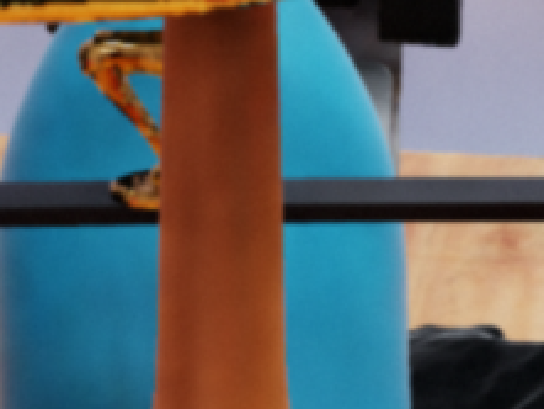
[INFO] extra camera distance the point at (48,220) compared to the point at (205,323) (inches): 4.2
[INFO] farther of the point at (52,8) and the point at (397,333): point at (397,333)
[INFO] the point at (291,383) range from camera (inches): 12.1
